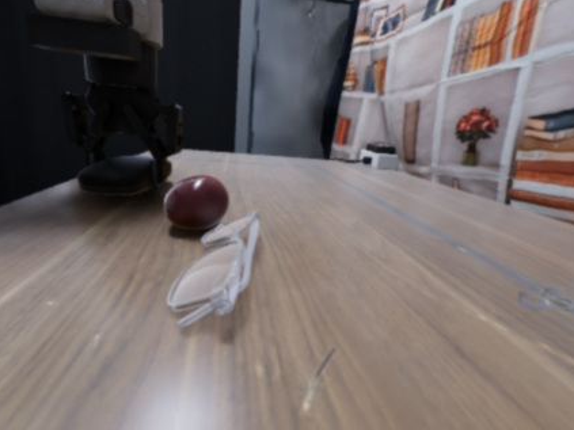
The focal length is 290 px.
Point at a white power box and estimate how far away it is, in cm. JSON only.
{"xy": [386, 158], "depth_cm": 87.0}
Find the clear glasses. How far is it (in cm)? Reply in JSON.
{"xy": [206, 274], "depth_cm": 16.6}
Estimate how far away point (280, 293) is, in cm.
18.8
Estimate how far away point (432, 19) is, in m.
0.71
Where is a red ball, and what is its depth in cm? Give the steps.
Position in the image: (185, 206)
Endpoints: (164, 202), (228, 202)
Size in pixels = 228 − 164 = 64 px
Physical size ≈ 5.7 cm
Distance from the camera = focal length × physical size / size in pixels = 290 × 5.7 / 64 = 25.8 cm
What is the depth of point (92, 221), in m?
0.28
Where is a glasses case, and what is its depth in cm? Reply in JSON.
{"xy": [101, 181], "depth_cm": 31.1}
